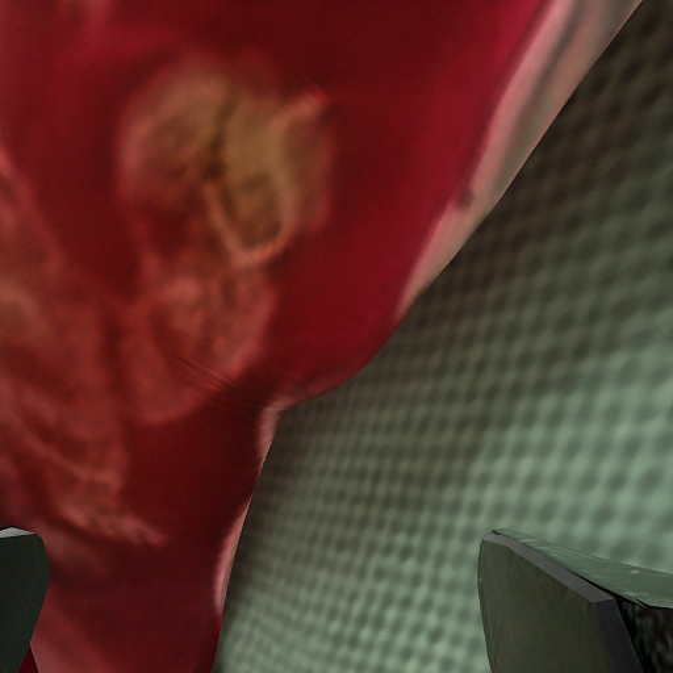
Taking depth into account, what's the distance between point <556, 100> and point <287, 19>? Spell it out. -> forty-eight millimetres
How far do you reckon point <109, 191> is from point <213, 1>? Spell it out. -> forty-four millimetres
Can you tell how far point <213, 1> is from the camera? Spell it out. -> one hundred thirty-three millimetres
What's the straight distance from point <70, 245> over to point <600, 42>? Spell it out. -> one hundred fourteen millimetres
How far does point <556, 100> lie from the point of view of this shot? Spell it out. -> one hundred eleven millimetres
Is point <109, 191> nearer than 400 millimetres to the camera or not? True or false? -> true
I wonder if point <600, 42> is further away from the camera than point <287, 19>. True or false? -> false
